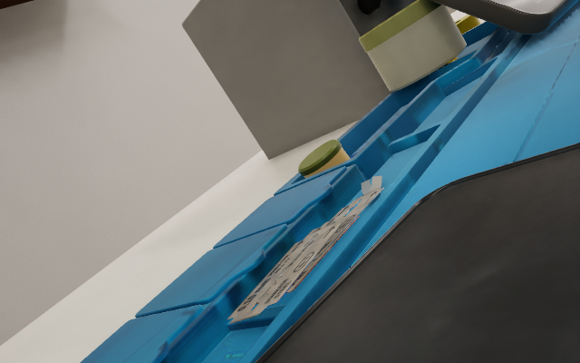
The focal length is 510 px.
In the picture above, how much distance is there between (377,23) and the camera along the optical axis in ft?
1.165

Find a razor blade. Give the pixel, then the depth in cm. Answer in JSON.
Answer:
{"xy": [307, 257], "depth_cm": 13.9}

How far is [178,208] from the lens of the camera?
1496 millimetres

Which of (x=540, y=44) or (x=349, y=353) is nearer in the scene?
(x=349, y=353)

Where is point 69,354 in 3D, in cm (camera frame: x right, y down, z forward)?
(-10.6, 8.3, 24.5)

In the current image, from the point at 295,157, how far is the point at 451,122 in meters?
0.227

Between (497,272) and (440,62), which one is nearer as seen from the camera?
(497,272)

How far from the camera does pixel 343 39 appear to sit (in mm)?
356

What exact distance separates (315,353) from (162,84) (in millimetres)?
1599

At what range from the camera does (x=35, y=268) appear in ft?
3.945

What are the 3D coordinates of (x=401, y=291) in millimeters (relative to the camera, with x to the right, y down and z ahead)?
(16, 16, 75)

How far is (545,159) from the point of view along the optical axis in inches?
3.72

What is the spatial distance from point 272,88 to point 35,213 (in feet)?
3.309

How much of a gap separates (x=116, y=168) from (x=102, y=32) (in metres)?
0.419

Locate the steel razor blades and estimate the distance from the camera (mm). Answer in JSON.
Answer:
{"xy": [371, 196], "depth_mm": 159}

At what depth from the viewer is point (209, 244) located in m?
0.289

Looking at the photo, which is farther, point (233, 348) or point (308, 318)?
point (233, 348)

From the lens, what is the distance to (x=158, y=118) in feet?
5.051

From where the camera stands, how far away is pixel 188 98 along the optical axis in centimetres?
163.4
